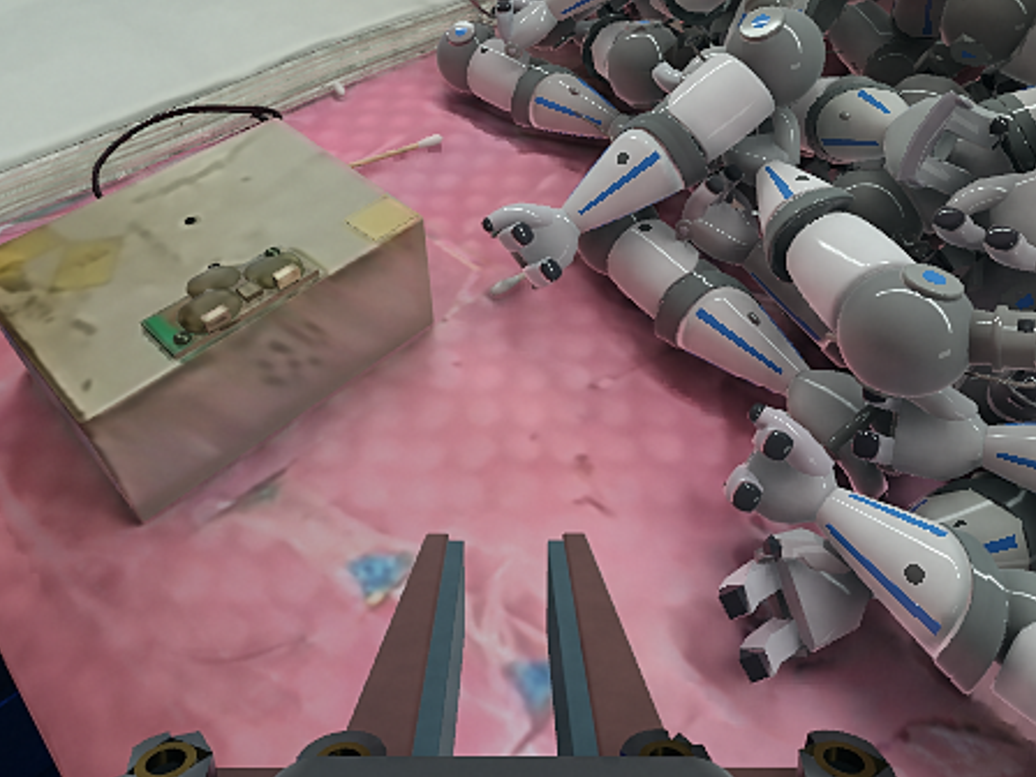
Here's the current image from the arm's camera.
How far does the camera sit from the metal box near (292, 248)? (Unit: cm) 26.6 centimeters
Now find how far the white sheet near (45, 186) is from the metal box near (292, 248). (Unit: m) 0.179 meters
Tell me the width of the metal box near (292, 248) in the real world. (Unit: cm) 12.4 centimeters
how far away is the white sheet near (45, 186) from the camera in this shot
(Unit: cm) 36.9 centimeters
